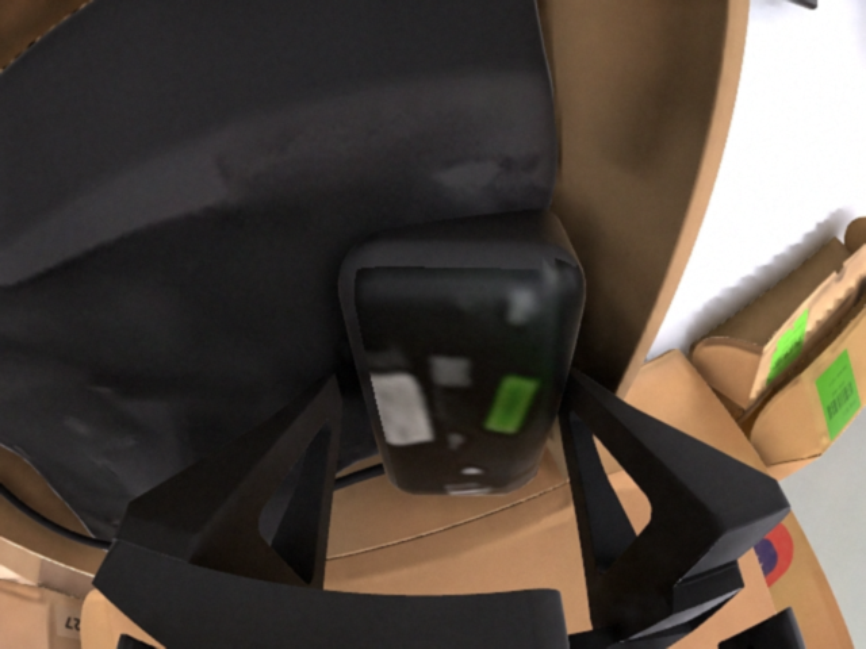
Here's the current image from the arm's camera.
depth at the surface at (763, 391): 21 cm
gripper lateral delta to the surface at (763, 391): right by 25 cm
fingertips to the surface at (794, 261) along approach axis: 15 cm
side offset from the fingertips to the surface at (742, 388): right by 22 cm
